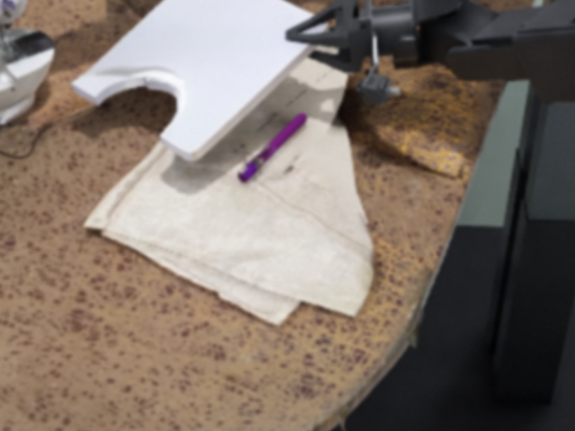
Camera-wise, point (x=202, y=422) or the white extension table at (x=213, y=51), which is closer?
Point (x=202, y=422).
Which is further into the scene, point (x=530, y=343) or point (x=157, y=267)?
Point (x=530, y=343).
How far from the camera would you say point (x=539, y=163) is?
179 cm.
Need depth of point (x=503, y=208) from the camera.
275 cm.
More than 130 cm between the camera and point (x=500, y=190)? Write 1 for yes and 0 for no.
1
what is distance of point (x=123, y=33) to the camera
187 cm.
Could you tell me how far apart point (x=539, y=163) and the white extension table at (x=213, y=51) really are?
42 cm.
